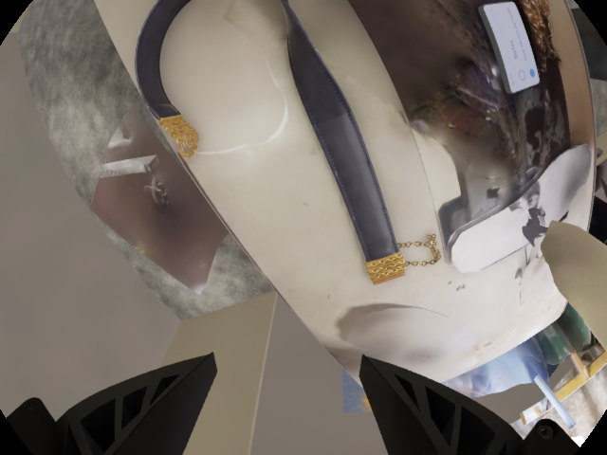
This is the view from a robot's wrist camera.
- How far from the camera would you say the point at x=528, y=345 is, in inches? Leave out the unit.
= 13.8
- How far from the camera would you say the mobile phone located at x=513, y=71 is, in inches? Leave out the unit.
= 4.9
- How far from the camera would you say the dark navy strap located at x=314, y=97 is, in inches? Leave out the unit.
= 6.3
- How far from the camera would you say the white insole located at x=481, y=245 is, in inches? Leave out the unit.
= 8.5
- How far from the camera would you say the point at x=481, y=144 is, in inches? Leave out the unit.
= 6.8
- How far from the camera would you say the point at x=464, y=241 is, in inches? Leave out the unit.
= 8.5
